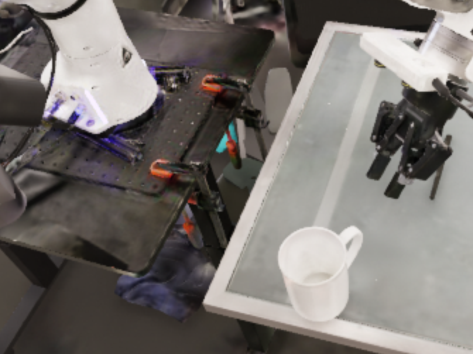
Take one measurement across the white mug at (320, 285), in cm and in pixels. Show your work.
Physical span: about 13.5 cm
Edge pixels: (320, 227), (320, 321)
Apparent span = 321 - 227 = 94 px
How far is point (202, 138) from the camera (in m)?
1.170
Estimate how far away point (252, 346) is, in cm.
194.6
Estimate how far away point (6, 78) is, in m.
0.383
